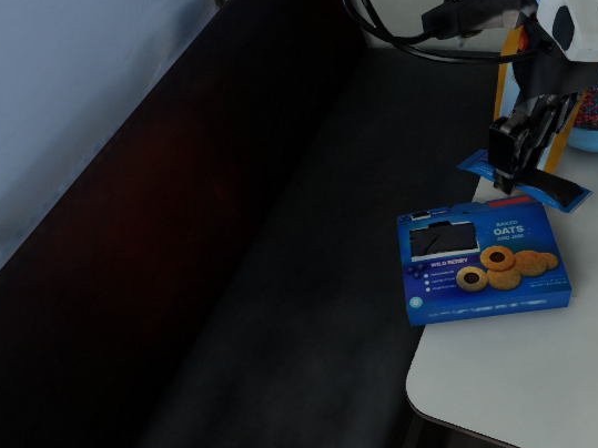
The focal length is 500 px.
Determine the physical width of the blue snack box near (493,246). In cm, please. 19.5
Need to know the nearer one: the blue snack box near (493,246) or the snack packet near (576,194). snack packet
